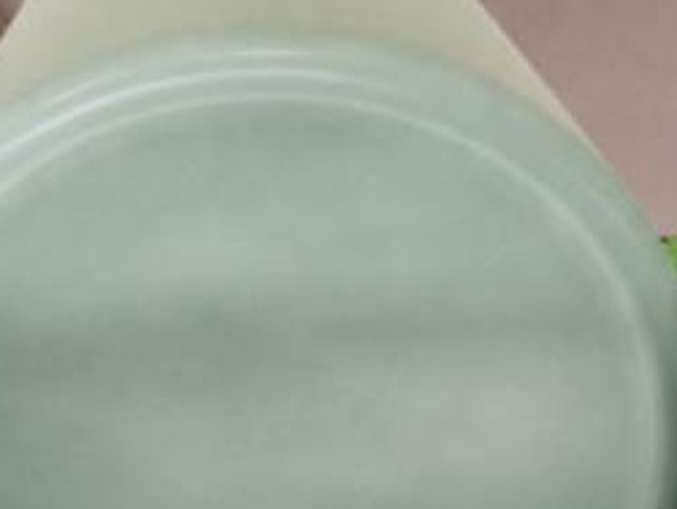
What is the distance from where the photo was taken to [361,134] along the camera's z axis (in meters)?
0.07

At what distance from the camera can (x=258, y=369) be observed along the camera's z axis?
3.08 inches

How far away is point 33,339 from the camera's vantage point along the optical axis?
0.249ft

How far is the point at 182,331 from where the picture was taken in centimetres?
7.7

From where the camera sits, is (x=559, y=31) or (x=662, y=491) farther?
(x=559, y=31)

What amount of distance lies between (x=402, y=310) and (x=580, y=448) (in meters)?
0.02

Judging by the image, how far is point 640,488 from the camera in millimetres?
84

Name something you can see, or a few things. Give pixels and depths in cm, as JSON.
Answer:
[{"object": "green cup", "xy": [272, 201], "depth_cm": 7.4}]

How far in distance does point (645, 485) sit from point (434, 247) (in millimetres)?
25

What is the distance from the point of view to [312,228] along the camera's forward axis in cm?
7.5

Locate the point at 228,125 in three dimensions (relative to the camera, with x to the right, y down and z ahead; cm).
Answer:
(-0.7, -0.9, 7.1)

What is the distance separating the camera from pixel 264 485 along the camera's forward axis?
0.08 m

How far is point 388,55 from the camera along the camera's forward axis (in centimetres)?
7.0

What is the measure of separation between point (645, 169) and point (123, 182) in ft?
0.80

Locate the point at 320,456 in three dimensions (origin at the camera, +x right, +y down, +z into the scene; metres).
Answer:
(-0.001, 0.015, 0.082)
